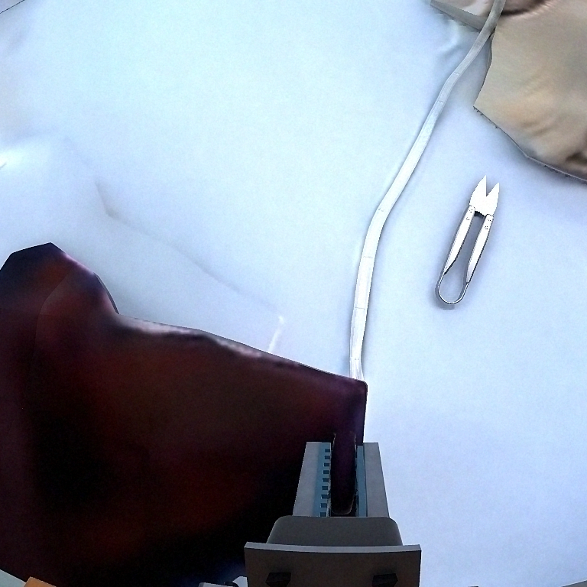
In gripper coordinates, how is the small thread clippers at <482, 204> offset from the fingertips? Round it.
10 cm right; 9 cm up; 18 cm forward.
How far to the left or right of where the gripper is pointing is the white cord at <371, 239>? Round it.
2 cm right.
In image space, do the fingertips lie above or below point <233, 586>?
Above.
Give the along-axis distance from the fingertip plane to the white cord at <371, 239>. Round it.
Roughly 17 cm.
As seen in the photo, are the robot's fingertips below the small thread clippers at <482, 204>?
Yes.
